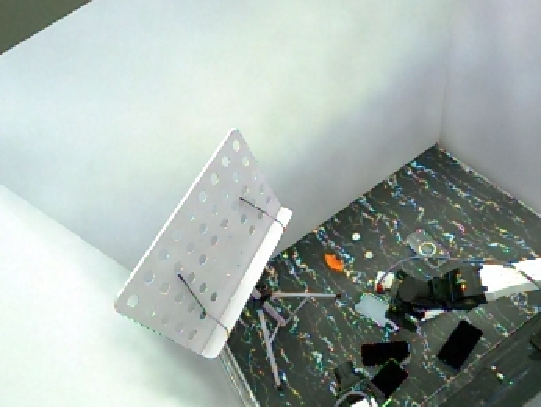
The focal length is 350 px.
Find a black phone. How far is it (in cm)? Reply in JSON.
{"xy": [377, 357], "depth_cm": 106.7}
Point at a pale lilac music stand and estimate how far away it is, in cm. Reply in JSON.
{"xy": [236, 248], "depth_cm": 76.5}
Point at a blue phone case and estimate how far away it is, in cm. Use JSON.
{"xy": [376, 315], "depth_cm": 113.6}
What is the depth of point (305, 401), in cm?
106.7
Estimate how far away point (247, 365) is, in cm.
116.5
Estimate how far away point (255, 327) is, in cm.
122.3
